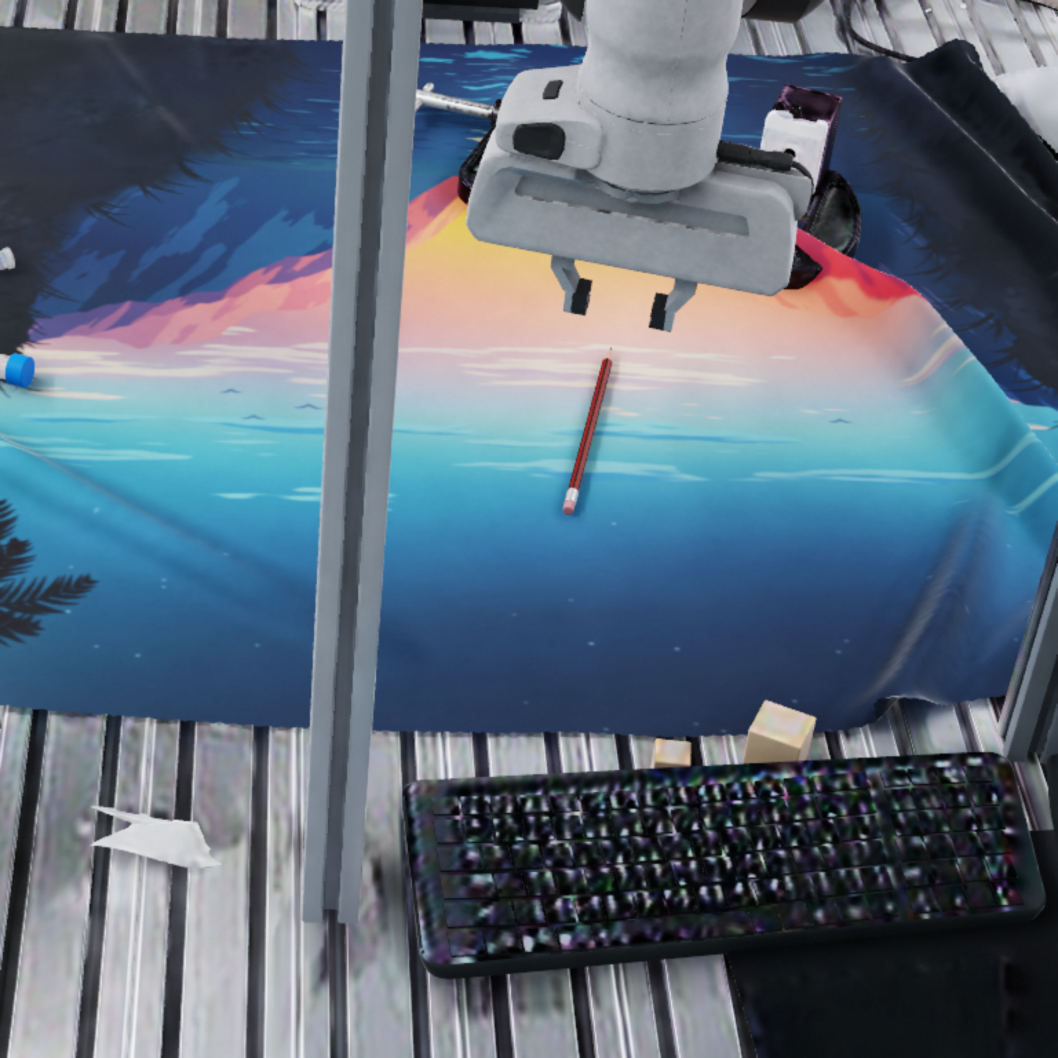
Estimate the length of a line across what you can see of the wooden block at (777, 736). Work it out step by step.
Real size ≈ 3.6 cm
Endpoints: (748, 730), (809, 743)
Size in pixels = √((809 - 748)² + (743 - 730)²) = 62 px
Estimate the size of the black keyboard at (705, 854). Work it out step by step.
Real size ≈ 33.6 cm
Endpoints: (410, 881), (1027, 825)
Size in pixels = √((1027 - 410)² + (881 - 825)²) = 620 px
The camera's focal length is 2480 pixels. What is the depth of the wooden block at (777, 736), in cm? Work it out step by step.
Depth = focal length × real size / size in pixels = 2480 × 3.6 / 62 = 144.0 cm
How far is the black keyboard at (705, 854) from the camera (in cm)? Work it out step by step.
Depth = focal length × real size / size in pixels = 2480 × 33.6 / 620 = 134.4 cm
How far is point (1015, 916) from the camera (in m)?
1.291
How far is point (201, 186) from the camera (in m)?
1.793
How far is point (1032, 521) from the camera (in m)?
1.564
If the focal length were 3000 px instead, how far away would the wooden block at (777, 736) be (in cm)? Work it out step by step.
Depth = focal length × real size / size in pixels = 3000 × 3.6 / 62 = 174.2 cm
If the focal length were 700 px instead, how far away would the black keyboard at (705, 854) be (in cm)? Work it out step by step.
Depth = focal length × real size / size in pixels = 700 × 33.6 / 620 = 37.9 cm
